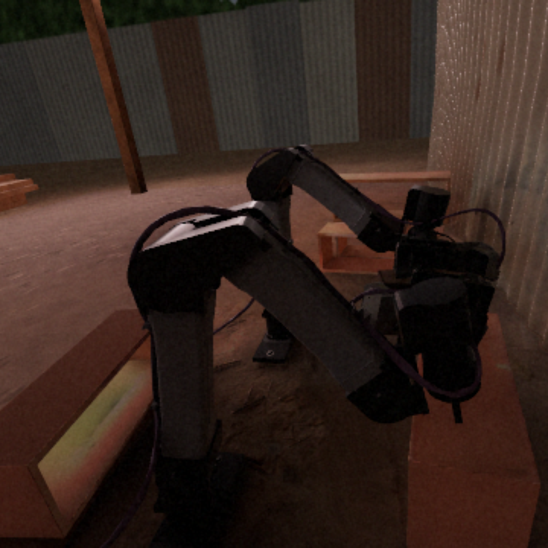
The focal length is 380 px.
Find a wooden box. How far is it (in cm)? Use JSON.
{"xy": [0, 481], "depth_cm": 45.4}
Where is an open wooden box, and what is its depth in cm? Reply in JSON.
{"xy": [396, 178], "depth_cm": 124.3}
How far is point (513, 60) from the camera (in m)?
1.06
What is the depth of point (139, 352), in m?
0.83
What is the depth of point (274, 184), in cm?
73.1
